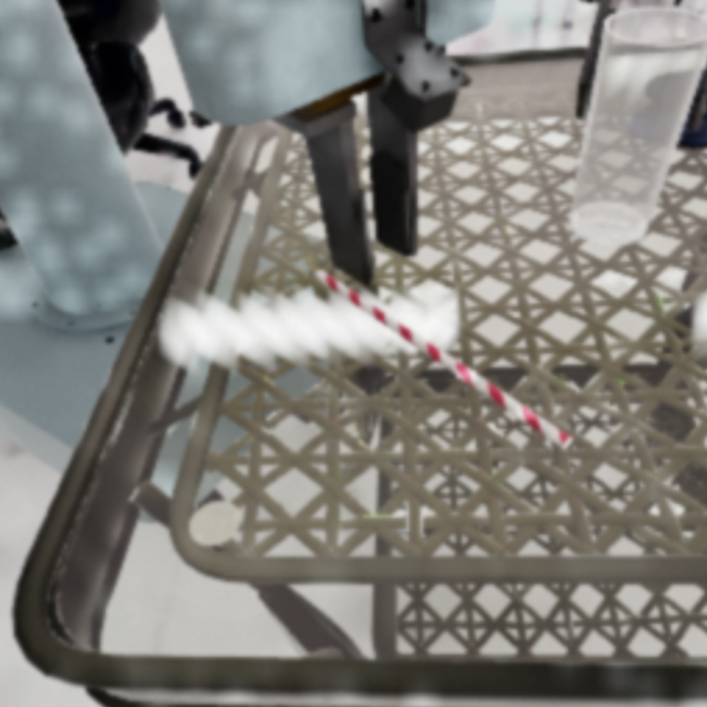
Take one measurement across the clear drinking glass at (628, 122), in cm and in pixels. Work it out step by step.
Physical span ≈ 5.4 cm
Edges: (590, 109), (678, 139)
Span in the image = √((678 - 590)² + (139 - 109)²) = 93 px
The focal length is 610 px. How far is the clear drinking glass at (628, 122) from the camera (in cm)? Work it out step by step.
Depth = focal length · physical span / span in the image = 610 · 5.4 / 93 = 35.4 cm
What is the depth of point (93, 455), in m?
0.319
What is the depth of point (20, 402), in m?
0.780
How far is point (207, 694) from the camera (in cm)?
27.1
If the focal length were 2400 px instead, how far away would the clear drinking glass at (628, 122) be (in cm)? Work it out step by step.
Depth = focal length · physical span / span in the image = 2400 · 5.4 / 93 = 139.4 cm
